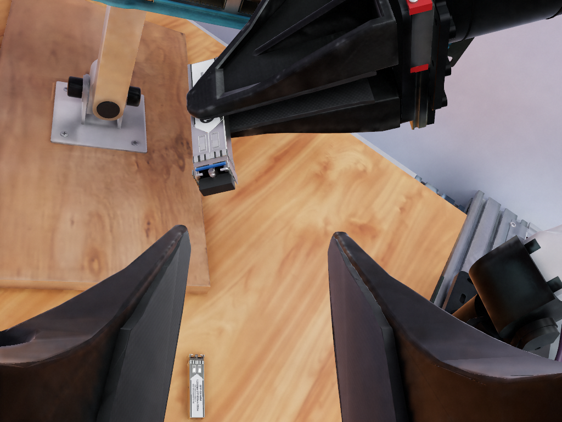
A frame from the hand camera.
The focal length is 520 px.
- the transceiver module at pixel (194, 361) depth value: 46.3 cm
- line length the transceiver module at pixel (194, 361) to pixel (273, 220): 20.9 cm
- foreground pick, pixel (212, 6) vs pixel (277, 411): pixel (212, 6)
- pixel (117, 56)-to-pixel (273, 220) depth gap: 12.7 cm
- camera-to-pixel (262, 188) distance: 64.7 cm
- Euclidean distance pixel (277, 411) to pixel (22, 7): 59.0 cm
